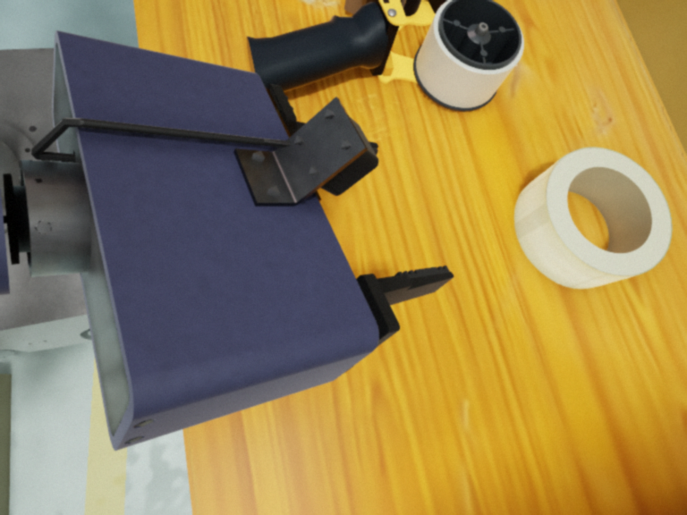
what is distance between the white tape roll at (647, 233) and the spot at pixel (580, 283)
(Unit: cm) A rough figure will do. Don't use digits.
Seven centimetres

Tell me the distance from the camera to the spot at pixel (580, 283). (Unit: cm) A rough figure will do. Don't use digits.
Thirty-six centimetres

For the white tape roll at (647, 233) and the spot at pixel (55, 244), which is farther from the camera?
The white tape roll at (647, 233)

